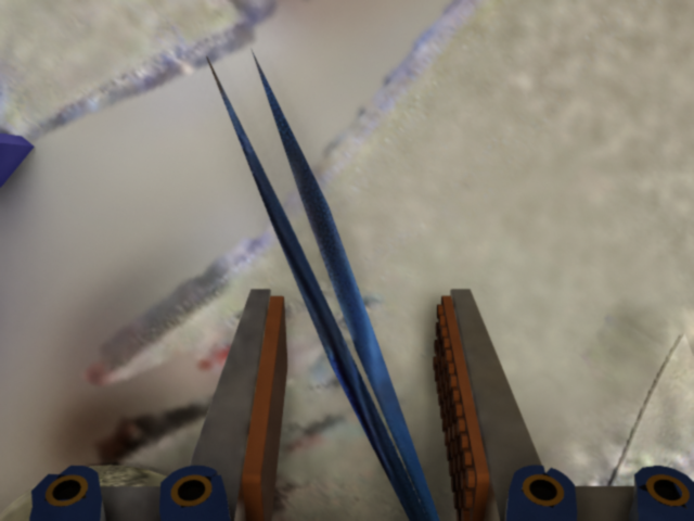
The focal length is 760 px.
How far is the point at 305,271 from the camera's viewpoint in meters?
0.19

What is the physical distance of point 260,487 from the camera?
0.401 feet

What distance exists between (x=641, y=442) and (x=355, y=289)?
8.4 centimetres

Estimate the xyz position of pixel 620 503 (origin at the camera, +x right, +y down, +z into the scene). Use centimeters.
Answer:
(4.2, 3.7, 11.6)

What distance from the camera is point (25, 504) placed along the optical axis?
0.598 ft

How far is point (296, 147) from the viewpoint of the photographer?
188 millimetres

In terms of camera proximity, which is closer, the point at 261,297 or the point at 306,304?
the point at 261,297

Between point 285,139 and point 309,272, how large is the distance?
0.03 m

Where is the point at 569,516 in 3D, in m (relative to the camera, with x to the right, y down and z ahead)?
(0.032, 0.036, 0.108)

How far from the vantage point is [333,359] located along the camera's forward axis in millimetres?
192

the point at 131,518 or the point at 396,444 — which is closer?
the point at 131,518

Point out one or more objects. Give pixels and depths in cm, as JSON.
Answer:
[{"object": "blue tweezers", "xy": [334, 347], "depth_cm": 19.2}]

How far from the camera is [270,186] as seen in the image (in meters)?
0.19

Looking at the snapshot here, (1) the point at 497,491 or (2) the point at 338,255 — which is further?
(2) the point at 338,255

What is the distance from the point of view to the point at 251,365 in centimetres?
14.4

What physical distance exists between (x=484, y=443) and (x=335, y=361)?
0.07m

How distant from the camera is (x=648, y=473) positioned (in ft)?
0.38

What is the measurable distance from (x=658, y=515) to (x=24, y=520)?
0.14 metres
